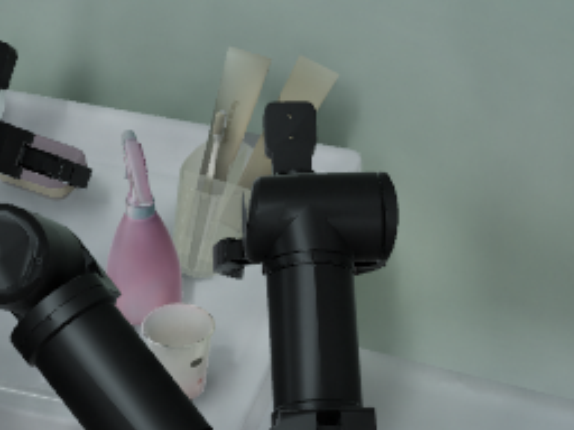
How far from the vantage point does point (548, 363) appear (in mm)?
2945

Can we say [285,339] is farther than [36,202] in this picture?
No

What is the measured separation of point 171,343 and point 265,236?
0.518 metres

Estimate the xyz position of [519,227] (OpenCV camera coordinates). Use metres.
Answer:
(0.274, 0.014, 2.845)

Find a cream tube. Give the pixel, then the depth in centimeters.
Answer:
[308,72], 272.5 centimeters

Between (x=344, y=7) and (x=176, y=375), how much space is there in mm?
537

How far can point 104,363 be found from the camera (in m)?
1.947

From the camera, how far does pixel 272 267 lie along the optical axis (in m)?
2.014

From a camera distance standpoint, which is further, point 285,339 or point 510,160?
point 510,160

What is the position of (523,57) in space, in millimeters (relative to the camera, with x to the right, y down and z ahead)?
(267, -179, 2709)

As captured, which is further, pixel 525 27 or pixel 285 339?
pixel 525 27

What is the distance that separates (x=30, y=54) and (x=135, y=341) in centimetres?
106.2

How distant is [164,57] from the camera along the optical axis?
2.894 m

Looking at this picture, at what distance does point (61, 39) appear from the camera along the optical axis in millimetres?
2936

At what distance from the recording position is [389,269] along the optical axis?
2953mm

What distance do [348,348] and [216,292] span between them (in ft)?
2.176

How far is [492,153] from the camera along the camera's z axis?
2799mm

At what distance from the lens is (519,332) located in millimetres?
2934
